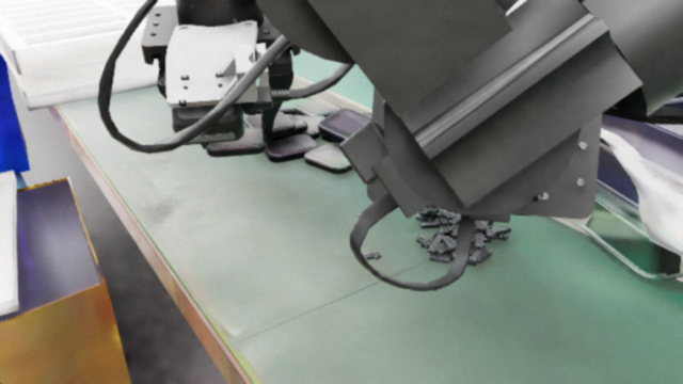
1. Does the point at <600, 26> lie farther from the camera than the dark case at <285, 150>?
Nope
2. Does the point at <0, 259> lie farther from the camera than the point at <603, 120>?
Yep
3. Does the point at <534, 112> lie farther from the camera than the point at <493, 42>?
Yep
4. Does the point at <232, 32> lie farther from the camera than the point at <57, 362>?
Nope
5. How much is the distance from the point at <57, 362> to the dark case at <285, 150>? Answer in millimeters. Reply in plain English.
The 3D distance between the point at <57, 362> and the dark case at <285, 150> comes to 704 mm.
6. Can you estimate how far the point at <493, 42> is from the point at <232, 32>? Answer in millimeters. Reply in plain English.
The direct distance between the point at <232, 32> and the point at <493, 42> works out to 269 mm.
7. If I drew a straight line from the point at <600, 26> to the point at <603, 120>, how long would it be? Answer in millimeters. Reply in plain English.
Measured point to point, the point at <600, 26> and the point at <603, 120> are 249 mm apart.
